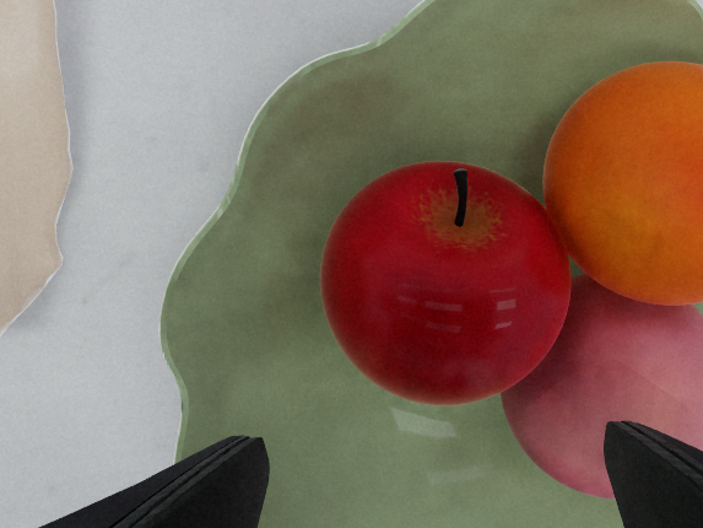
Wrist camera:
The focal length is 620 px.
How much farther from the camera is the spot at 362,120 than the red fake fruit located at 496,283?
About 0.032 metres.
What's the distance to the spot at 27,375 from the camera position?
Around 0.227 metres.
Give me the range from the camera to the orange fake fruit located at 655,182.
Maybe 0.150 metres.
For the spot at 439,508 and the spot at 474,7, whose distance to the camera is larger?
The spot at 439,508, it's more distant.
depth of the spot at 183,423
It's roughly 0.173 metres from the lens.
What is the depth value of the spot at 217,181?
0.222 metres, roughly.
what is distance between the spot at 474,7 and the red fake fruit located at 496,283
About 0.076 metres.
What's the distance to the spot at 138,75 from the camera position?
About 0.210 metres from the camera.
